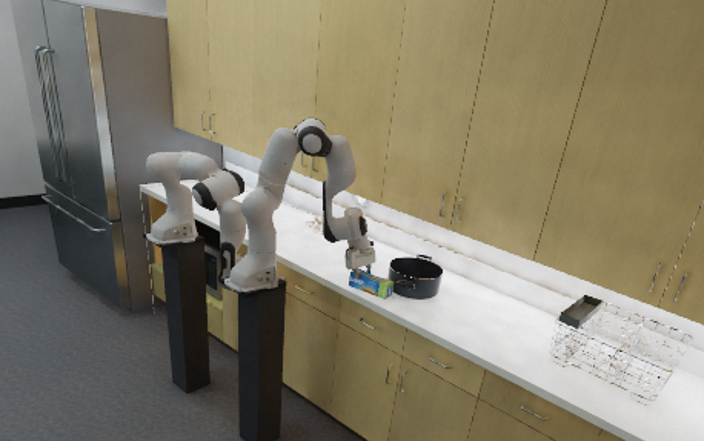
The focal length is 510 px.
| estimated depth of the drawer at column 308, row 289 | 8.0 feet |
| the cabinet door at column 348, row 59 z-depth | 7.6 feet |
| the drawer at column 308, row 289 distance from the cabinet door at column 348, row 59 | 3.4 feet |
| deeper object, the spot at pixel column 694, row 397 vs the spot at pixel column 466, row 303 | the spot at pixel column 466, row 303 |
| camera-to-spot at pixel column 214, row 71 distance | 9.8 feet |
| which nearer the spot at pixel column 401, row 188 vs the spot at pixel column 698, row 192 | the spot at pixel column 698, row 192 |
